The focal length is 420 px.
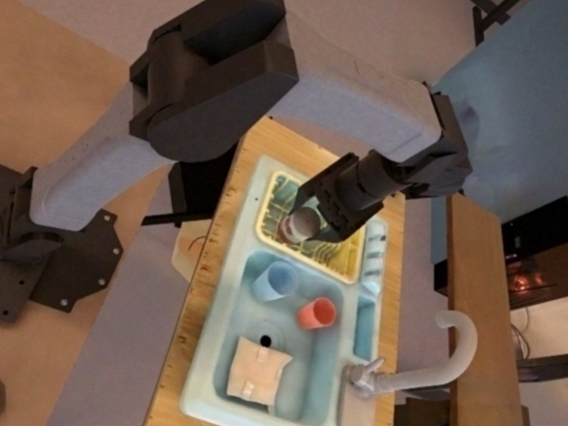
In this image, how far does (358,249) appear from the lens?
26.83 inches

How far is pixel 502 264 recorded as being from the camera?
0.88m

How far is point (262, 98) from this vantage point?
280 millimetres

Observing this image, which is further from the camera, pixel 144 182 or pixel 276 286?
pixel 144 182

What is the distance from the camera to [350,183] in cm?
52.5

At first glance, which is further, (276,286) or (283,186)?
(283,186)

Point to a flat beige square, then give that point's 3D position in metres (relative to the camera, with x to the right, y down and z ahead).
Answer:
(245, 379), at (-0.051, 0.217, 0.544)

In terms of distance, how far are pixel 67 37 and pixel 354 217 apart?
1.933 ft

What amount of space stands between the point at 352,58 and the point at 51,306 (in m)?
0.48

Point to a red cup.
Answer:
(317, 310)

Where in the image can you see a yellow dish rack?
(344, 253)

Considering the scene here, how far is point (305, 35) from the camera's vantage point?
0.989ft

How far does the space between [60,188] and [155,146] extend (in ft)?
0.48

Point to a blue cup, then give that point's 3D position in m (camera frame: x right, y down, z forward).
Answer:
(278, 280), at (-0.008, 0.101, 0.622)

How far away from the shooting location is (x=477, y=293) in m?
0.80

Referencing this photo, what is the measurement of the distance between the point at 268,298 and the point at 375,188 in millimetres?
224

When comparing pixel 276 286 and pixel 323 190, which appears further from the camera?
pixel 276 286

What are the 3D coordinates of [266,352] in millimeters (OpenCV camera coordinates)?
(-24, 193, 575)

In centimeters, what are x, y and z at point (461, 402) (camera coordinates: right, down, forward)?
(28.2, 30.1, 66.6)

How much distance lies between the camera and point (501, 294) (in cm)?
83.4

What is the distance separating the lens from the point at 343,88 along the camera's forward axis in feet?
1.04
